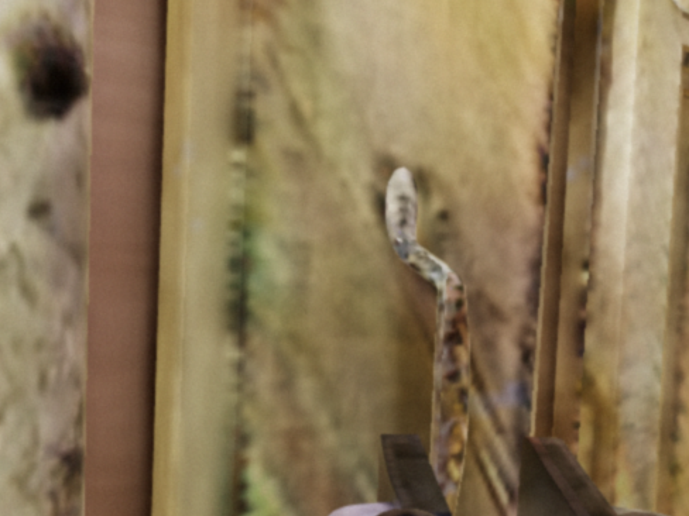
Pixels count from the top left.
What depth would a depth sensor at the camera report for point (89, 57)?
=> about 162 mm
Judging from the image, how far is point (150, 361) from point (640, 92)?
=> about 202 mm
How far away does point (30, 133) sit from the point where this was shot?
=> about 149 mm
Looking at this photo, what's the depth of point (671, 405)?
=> about 354 mm
